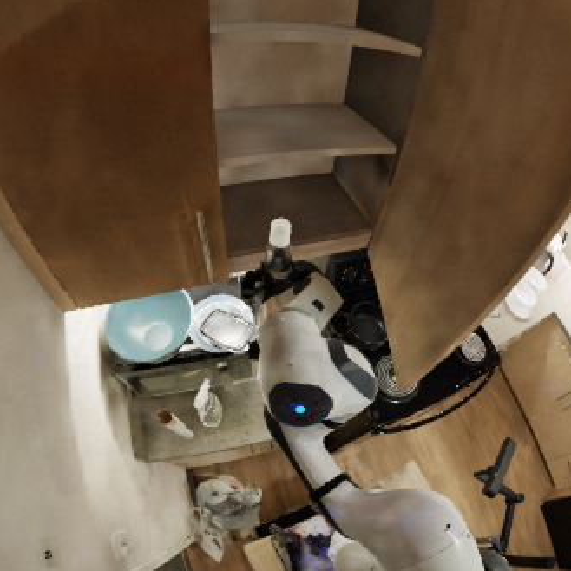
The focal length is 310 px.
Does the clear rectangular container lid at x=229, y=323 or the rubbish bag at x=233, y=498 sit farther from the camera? the rubbish bag
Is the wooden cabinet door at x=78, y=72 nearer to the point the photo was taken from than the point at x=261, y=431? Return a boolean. true
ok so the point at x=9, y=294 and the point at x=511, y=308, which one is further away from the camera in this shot The point at x=511, y=308 is more distant.
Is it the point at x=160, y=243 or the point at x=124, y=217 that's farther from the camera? The point at x=160, y=243 is further.
